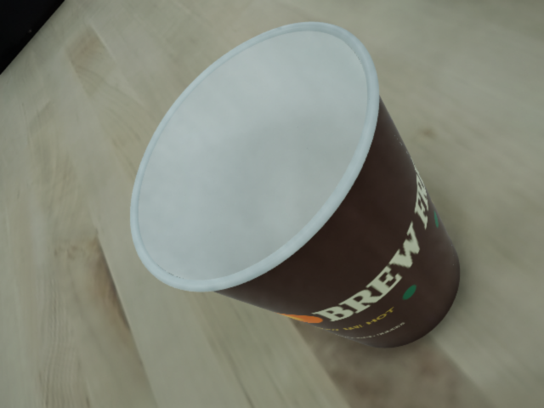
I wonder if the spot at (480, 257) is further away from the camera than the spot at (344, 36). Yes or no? Yes
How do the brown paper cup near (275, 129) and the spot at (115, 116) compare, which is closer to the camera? Closer: the brown paper cup near (275, 129)
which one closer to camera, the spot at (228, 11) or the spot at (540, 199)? It looks like the spot at (540, 199) is nearer.
